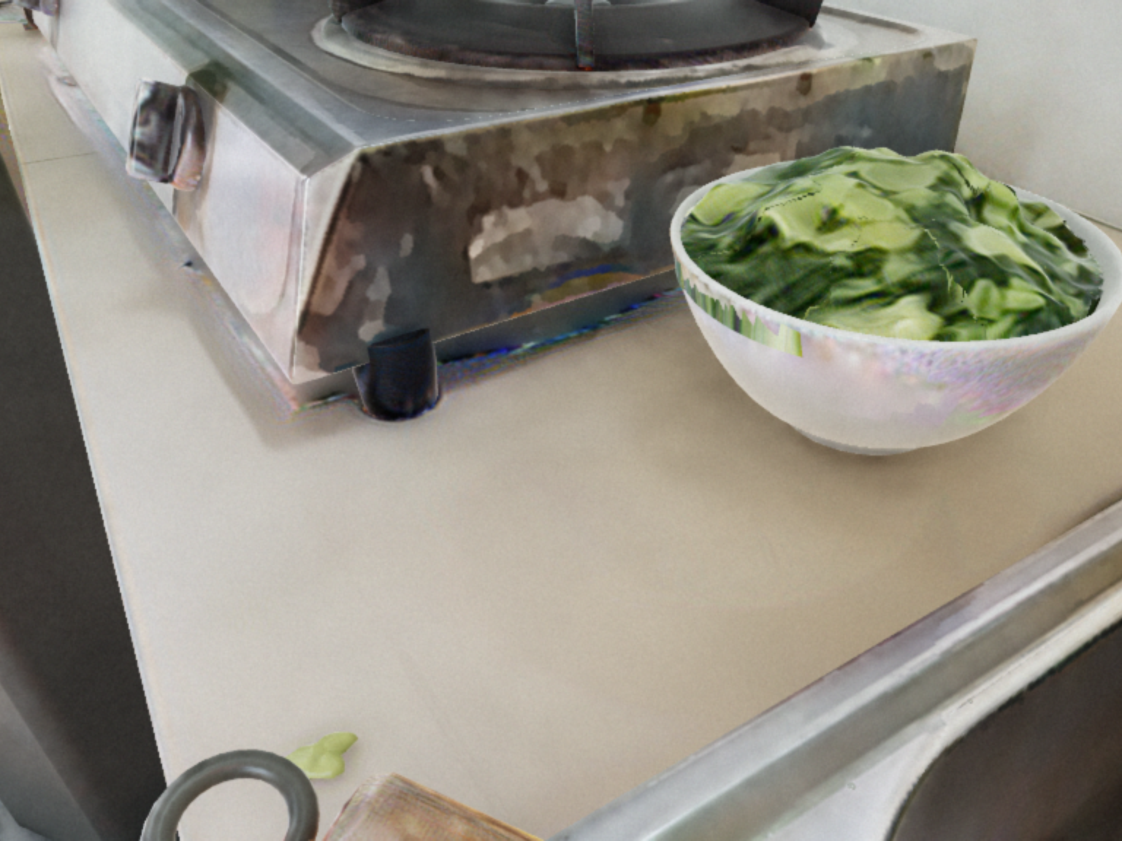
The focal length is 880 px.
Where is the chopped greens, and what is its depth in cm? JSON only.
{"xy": [875, 196], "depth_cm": 29.2}
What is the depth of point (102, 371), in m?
0.368
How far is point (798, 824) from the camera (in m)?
0.218
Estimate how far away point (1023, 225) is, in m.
0.307
